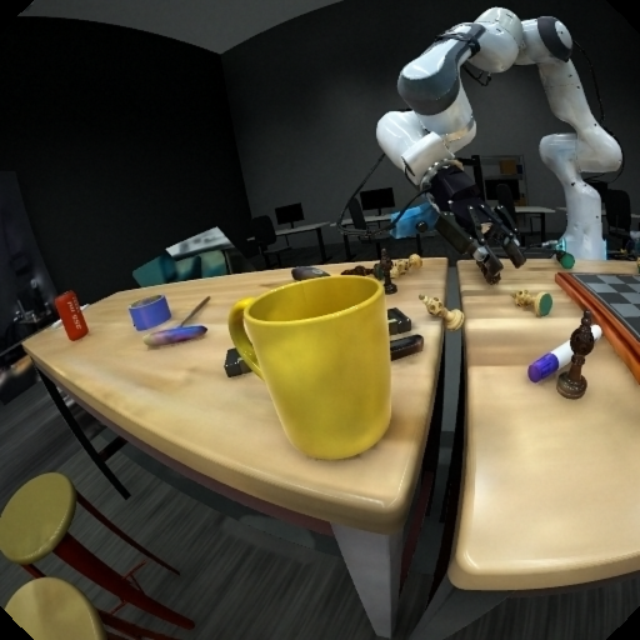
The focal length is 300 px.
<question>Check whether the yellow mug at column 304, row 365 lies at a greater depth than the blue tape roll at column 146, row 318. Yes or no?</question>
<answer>No</answer>
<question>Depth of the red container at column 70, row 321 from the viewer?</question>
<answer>The red container at column 70, row 321 sits about 574 mm away.</answer>
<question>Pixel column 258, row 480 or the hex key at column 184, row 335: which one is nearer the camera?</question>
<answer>I'd say pixel column 258, row 480.</answer>
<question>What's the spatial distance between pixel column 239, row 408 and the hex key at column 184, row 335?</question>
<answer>Roughly 226 mm in a straight line.</answer>
